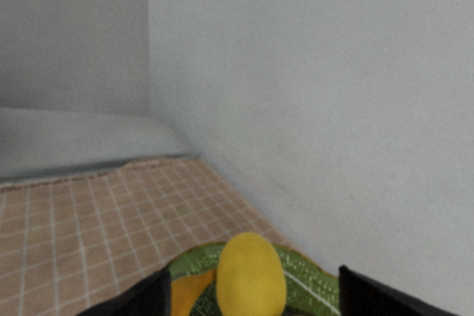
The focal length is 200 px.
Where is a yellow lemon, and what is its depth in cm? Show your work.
Pixel: (245, 303)
Opposite edges: (215, 286), (285, 286)
Span in pixels = 285 − 215 = 70 px
True span ≈ 6.0 cm
Depth = focal length × true span / span in pixels = 200 × 6.0 / 70 = 17.1 cm
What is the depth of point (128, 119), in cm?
101.5
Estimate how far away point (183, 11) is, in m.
0.756
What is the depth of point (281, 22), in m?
0.452
